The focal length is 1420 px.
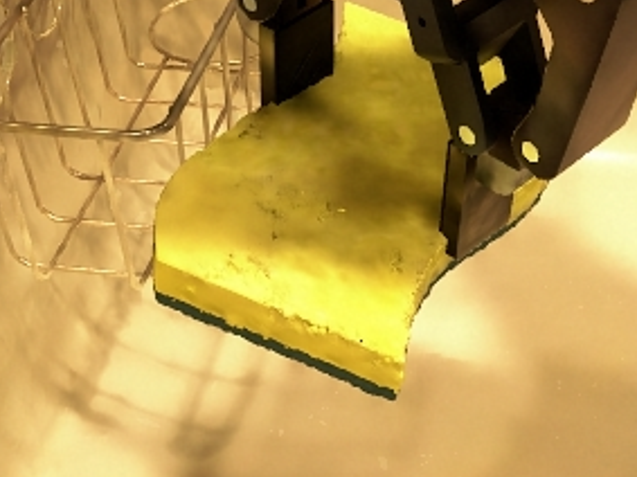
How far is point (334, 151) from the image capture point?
0.373 m

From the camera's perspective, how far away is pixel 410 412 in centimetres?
50.0

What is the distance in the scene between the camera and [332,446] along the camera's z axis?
19.35 inches

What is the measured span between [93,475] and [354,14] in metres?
0.180

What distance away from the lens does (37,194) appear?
467mm

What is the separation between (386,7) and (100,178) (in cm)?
17.2

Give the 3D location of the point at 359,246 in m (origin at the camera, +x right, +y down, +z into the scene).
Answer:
(0.010, 0.002, 0.352)

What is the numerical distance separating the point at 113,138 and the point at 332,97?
62 millimetres

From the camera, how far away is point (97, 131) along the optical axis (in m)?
0.394

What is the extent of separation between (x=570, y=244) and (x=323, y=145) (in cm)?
21.3

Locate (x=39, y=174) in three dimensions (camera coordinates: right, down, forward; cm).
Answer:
(-9.6, -2.2, 49.0)

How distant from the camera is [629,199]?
1.894 feet

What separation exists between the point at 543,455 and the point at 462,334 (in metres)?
0.064

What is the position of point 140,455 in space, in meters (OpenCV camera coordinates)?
(-0.061, 0.074, 0.489)

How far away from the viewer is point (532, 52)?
12.98 inches

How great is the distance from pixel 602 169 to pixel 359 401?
0.157 m

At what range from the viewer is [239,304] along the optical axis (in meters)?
0.343

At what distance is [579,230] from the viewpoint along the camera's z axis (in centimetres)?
56.7
